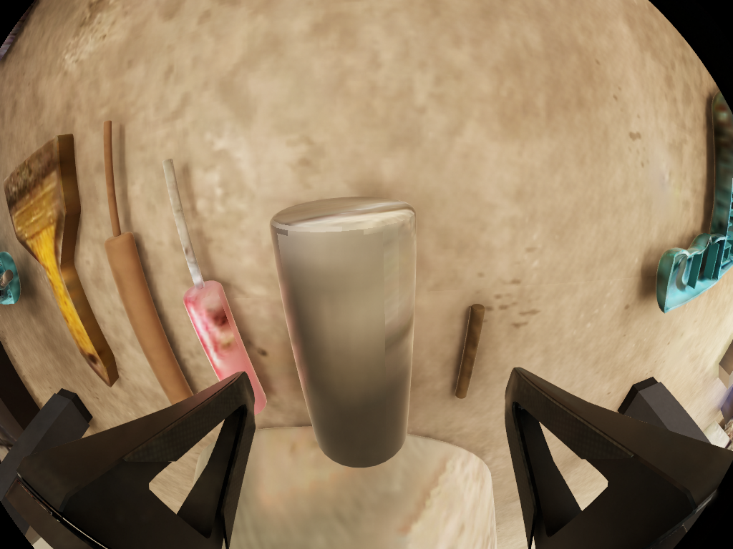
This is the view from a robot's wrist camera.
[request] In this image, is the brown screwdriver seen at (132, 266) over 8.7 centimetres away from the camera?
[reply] Yes.
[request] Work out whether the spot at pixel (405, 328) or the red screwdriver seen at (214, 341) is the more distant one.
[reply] The red screwdriver seen at (214, 341).
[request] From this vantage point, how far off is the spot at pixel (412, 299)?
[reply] 11 centimetres.
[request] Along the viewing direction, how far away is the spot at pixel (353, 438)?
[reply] 12 centimetres.
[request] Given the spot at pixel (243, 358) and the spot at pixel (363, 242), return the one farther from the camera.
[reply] The spot at pixel (243, 358).
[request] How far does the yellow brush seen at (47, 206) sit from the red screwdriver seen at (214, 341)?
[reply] 15 centimetres.
